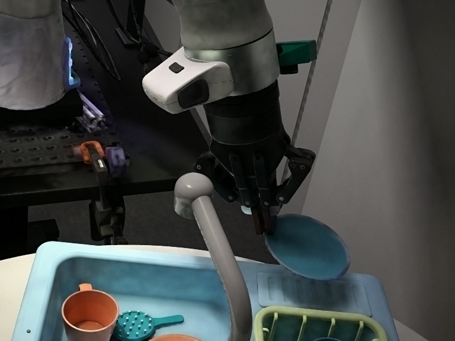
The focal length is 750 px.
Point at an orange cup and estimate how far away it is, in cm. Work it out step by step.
Pixel: (95, 309)
Edges: (61, 312), (119, 312)
Size in the image = 119 - 61 = 58 px
Real size ≈ 5.8 cm
Depth = focal length · real size / size in the image = 750 · 5.8 / 58 = 75.0 cm
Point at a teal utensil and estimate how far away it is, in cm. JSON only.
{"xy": [124, 326], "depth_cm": 81.8}
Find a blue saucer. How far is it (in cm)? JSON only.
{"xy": [301, 251], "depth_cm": 81.8}
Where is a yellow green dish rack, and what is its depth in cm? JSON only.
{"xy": [362, 318], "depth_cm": 80.3}
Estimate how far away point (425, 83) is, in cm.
169.9
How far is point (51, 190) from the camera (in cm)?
107.0
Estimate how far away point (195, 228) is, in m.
2.71
